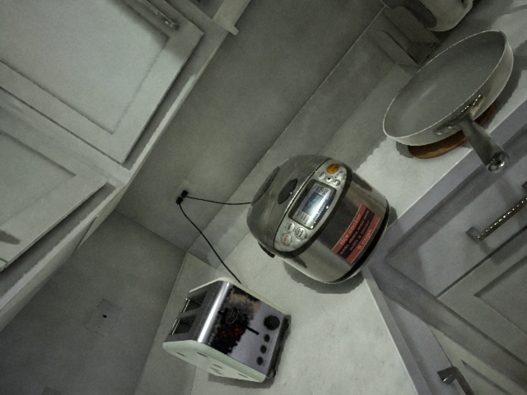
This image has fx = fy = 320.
**The rice cooker at pixel x=311, y=234 width?
A. 10.1 centimeters B. 27.6 centimeters C. 45.6 centimeters D. 16.7 centimeters**
B. 27.6 centimeters

**Identify whichever of the wall socket at pixel x=179, y=189 and the toaster at pixel x=245, y=335 lies farther from the camera.
A. the toaster B. the wall socket**
B. the wall socket

**What's the camera depth reading for the rice cooker at pixel x=311, y=234?
A. 84.1 centimeters B. 34.7 centimeters C. 54.1 centimeters D. 130.9 centimeters**
C. 54.1 centimeters

